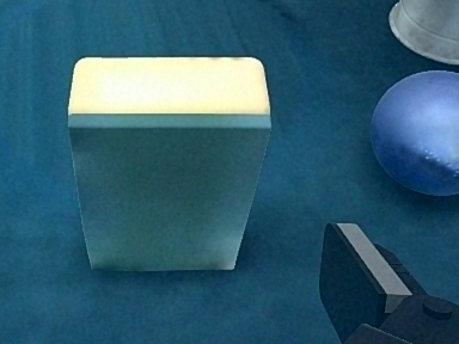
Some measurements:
(1) how much sideways and how much vertical for the gripper to target the purple blue ball at (x=445, y=121)
Solution: 12.7 cm right, 0.8 cm up.
(2) As seen by the hand camera, should the hand move up or down to line up on the sponge at (x=128, y=131)?
Solution: Up.
(3) Work out how far the gripper fingertips are from the point at (x=1, y=197).
Solution: 15.7 cm.
(4) Quick check: fingertips to the sponge at (x=128, y=131), along the approach axis, how far?
Solution: 3.5 cm.
(5) For alignment with the sponge at (x=128, y=131), what lateral step should the arm take?
Solution: 1.1 cm left.
